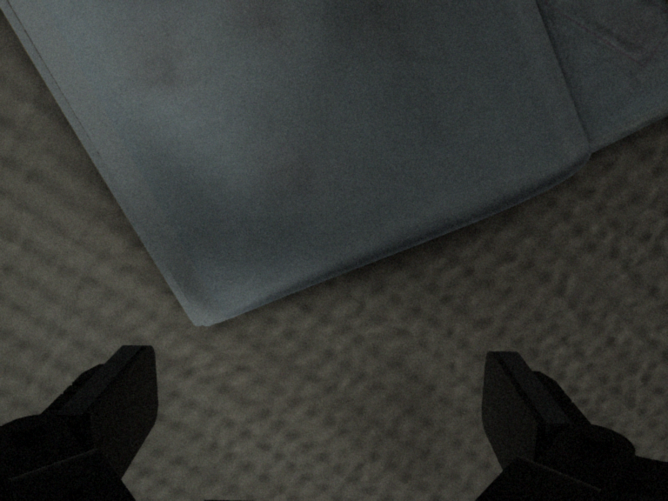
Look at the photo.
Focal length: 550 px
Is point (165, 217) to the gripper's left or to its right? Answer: left
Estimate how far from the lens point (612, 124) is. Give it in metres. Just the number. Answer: 0.175
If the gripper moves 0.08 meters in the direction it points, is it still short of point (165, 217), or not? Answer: No
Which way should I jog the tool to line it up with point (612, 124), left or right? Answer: right
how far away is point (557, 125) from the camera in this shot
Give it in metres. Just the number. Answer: 0.161
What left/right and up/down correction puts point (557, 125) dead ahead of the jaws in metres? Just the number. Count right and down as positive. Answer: [0.069, -0.065]
